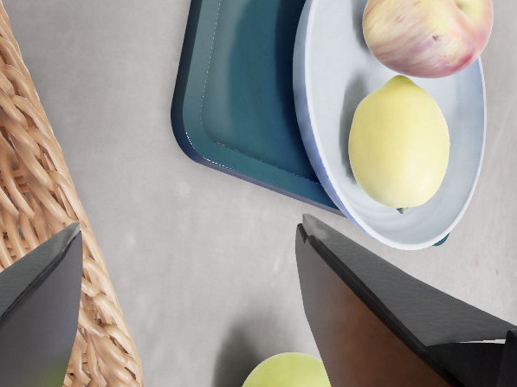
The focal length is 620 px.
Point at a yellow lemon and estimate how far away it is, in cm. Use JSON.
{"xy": [395, 115], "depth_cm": 34.5}
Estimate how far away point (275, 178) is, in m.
0.344
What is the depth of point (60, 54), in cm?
27.2
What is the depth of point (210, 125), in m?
0.319
